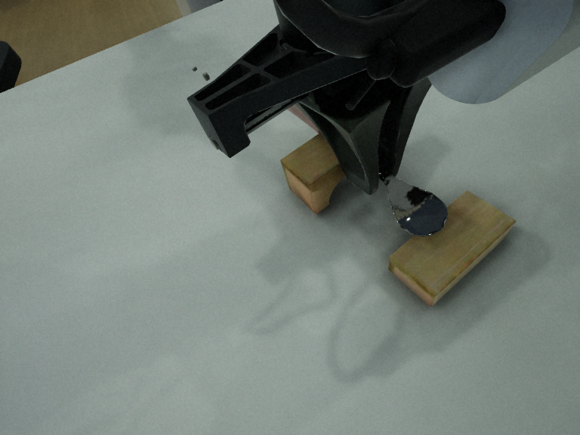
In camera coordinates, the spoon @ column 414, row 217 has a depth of 7 in.
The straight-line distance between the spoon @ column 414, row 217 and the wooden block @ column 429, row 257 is 1 in.
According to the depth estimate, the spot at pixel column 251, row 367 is 7 in from the camera.
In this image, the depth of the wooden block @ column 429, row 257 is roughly 7 in.
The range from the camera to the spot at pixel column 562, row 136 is 9 in.
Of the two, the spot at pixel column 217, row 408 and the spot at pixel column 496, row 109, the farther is the spot at pixel column 496, row 109.
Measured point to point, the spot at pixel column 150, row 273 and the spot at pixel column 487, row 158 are 9 in apart.
